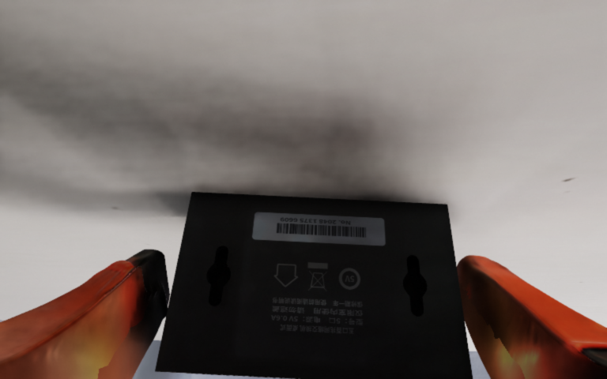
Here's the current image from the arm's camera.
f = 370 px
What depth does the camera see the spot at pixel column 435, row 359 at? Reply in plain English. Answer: The spot at pixel column 435, row 359 sits about 9.8 centimeters away.
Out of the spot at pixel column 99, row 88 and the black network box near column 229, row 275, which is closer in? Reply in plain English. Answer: The spot at pixel column 99, row 88, I think.
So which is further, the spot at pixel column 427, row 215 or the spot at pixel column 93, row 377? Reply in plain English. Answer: The spot at pixel column 427, row 215 lies farther out.
